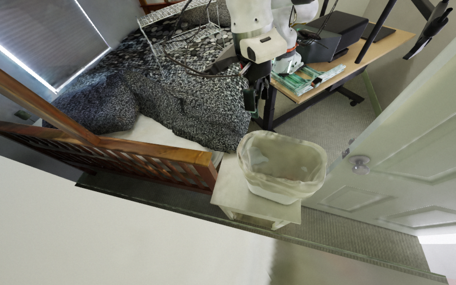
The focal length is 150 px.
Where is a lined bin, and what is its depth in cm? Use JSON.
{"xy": [270, 160], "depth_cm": 67.0}
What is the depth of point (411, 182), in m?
0.632
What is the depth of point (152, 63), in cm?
144.6
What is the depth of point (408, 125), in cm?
43.3
